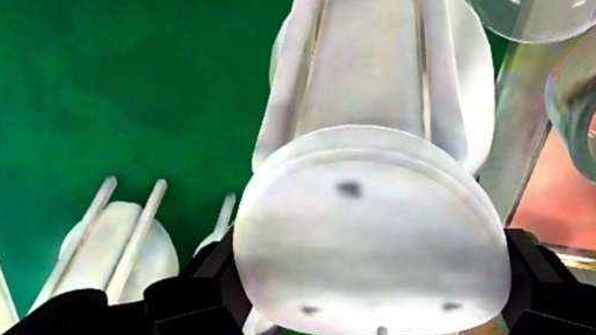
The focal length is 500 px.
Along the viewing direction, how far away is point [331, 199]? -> Roughly 10.8 cm from the viewpoint.
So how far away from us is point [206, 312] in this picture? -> Around 9.1 cm.
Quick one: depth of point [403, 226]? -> Roughly 11.2 cm from the viewpoint.
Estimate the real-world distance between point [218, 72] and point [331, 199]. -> 29.6 cm or so.
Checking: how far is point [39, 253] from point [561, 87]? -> Roughly 49.5 cm.
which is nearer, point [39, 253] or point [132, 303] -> The nearer one is point [132, 303].
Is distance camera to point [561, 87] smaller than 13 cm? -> no
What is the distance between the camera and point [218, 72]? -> Maybe 38.7 cm.
